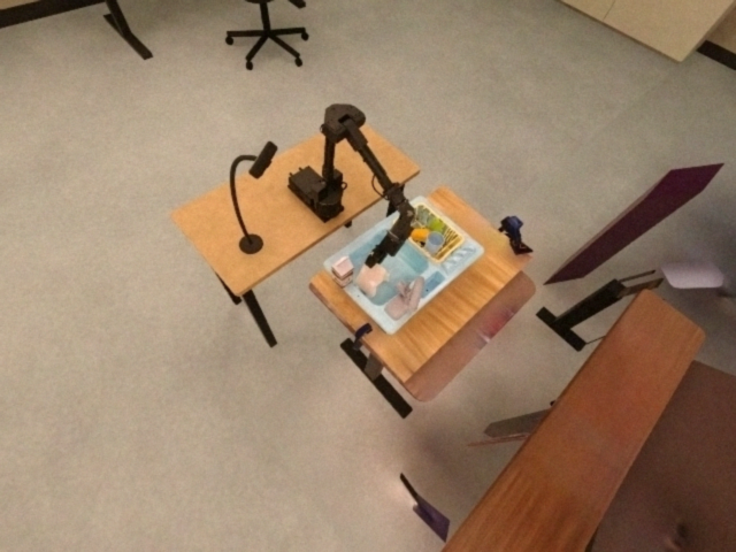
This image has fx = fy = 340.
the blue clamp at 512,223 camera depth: 106.8 centimeters
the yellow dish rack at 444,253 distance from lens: 100.6 centimeters
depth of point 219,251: 104.8 centimeters
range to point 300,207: 115.4 centimeters
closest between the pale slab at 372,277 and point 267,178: the pale slab at 372,277
